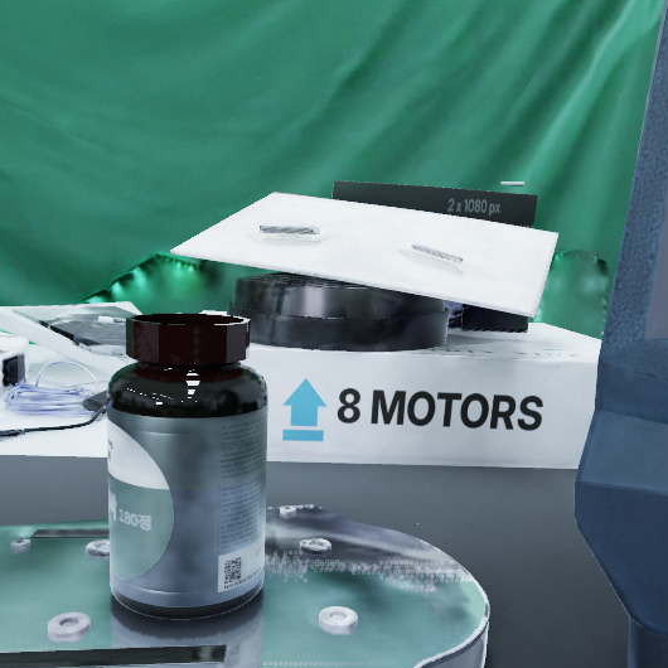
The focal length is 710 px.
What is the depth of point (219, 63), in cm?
130.5
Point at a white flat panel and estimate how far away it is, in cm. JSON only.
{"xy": [463, 274], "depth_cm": 57.2}
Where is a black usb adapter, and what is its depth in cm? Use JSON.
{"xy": [95, 405], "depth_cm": 78.8}
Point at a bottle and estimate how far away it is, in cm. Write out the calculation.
Location: (193, 475)
Endpoints: (187, 313), (187, 618)
Size in pixels = 618 - 313 = 305 px
Real size ≈ 12.3 cm
Distance from the camera = focal length * real size / size in pixels = 710 * 12.3 / 305 = 28.6 cm
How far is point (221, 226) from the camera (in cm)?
66.2
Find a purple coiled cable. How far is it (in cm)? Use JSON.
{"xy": [32, 411], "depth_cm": 78.7}
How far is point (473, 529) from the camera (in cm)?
43.7
